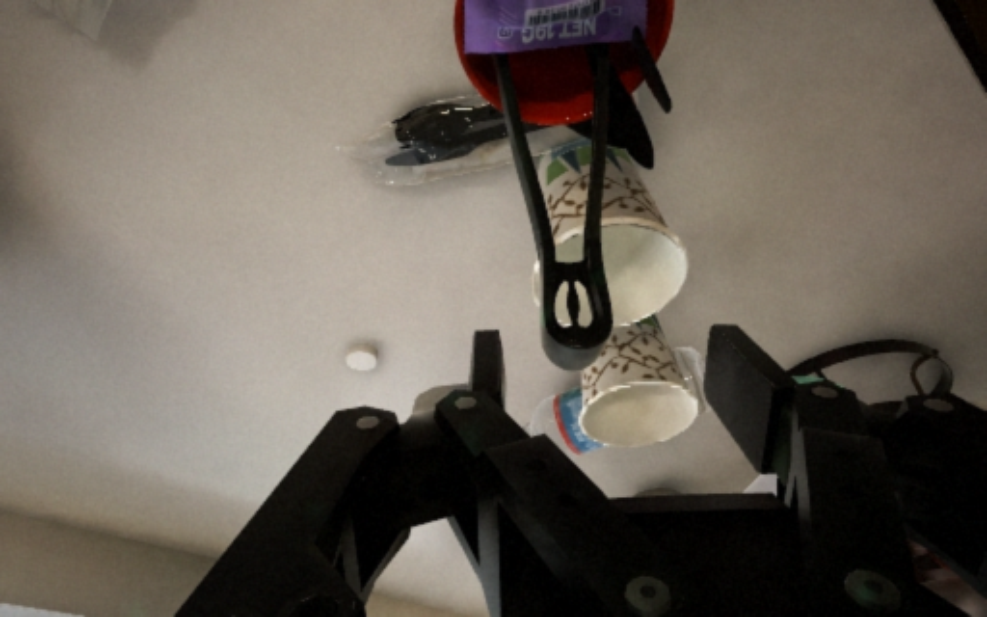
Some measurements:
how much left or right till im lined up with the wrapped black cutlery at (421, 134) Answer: 2.7 inches left
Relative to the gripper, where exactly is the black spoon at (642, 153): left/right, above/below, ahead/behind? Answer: 1.3 inches right / 1.7 inches up / 4.0 inches forward
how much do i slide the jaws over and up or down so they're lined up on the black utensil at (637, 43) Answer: 1.2 inches right / 3.3 inches up
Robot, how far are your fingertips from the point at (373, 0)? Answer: About 10.6 inches
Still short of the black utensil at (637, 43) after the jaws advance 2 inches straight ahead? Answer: Yes
